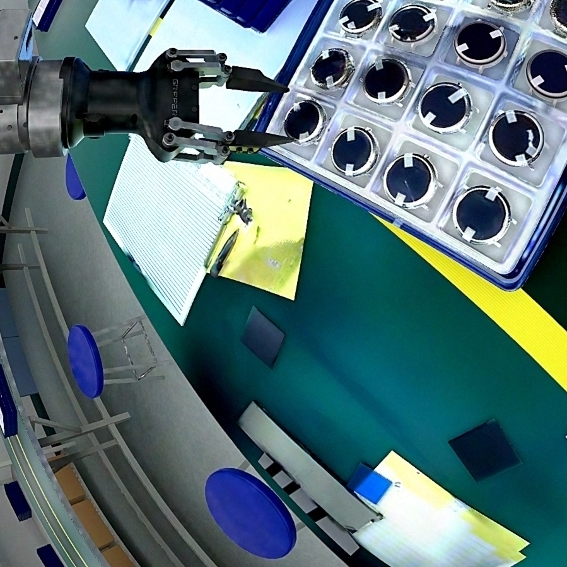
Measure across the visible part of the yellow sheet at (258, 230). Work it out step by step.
Real span ≈ 14.1 cm
Endpoints: (250, 284), (268, 166)
Apparent span = √((268 − 250)² + (284 − 166)²) = 119 px
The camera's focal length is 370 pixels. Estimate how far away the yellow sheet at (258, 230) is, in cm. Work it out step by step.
Distance = focal length × real span ÷ apparent span = 370 × 14.1 ÷ 119 = 43.8 cm
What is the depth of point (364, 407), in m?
0.37
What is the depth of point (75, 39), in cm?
77.4
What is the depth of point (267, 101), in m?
0.35
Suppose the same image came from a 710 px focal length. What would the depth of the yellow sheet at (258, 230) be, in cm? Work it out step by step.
Distance = focal length × real span ÷ apparent span = 710 × 14.1 ÷ 119 = 84.1 cm
